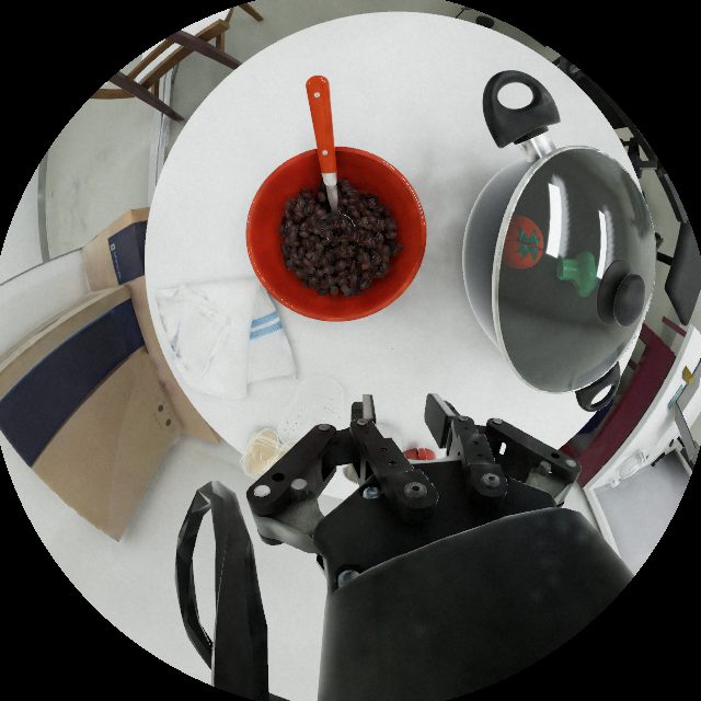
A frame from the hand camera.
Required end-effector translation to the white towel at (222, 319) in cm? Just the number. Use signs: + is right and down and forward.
[-20.3, -4.7, 14.6]
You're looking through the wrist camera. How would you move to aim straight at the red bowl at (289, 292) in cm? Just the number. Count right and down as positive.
[-9.4, -7.6]
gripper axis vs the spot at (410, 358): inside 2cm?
No
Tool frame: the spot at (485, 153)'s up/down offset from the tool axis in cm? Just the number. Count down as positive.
-24.1
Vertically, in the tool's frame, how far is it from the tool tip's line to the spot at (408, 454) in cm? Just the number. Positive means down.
19.1
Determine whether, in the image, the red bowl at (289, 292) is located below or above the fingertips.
Above
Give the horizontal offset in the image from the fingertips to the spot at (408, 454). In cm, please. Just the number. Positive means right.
6.5
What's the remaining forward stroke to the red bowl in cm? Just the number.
9.1
